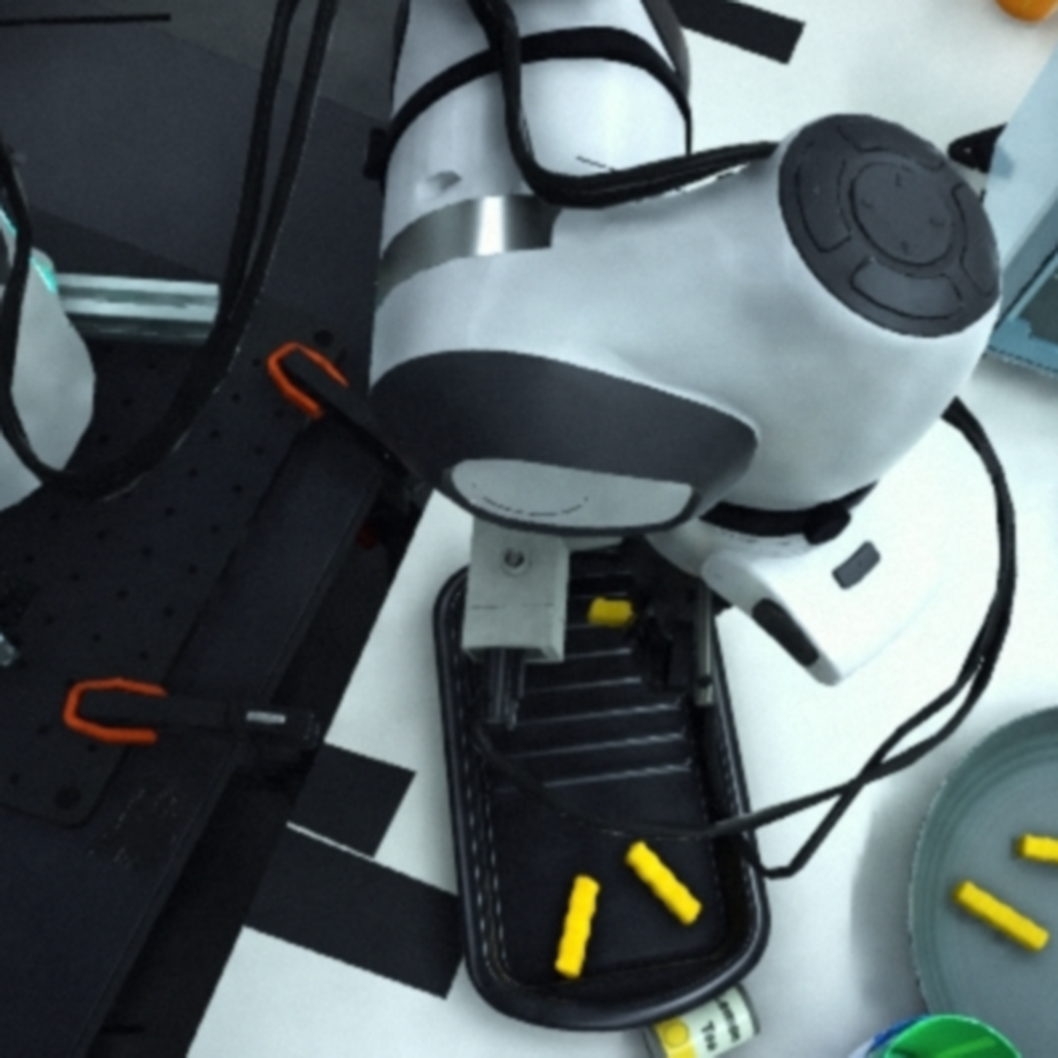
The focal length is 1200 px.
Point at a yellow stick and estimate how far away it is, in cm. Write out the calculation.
Position in the image: (575, 955)
Opposite edges: (566, 976), (588, 877)
Apparent span = sqrt((588 - 566)**2 + (976 - 877)**2) = 101 px
True span ~ 4.8 cm
Distance from the camera = focal length * true span / apparent span = 1200 * 4.8 / 101 = 57.0 cm
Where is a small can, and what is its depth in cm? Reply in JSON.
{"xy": [737, 1016], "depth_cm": 59.0}
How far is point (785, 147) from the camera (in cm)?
31.3
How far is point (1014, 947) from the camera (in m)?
0.652
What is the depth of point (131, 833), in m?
0.584
